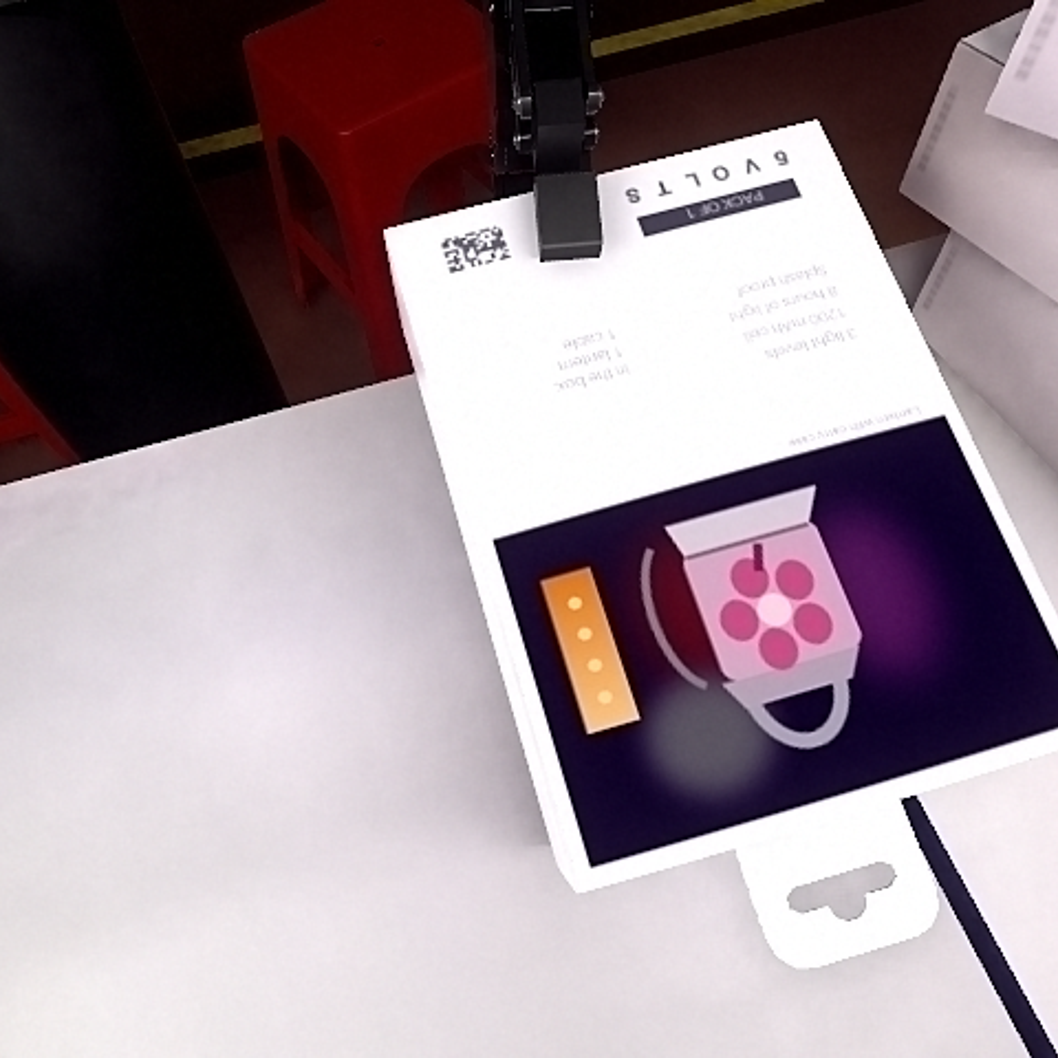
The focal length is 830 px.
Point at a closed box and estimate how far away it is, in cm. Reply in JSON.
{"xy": [818, 655], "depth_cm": 17.7}
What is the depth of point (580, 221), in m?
0.20
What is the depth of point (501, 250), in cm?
20.8
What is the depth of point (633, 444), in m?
0.19
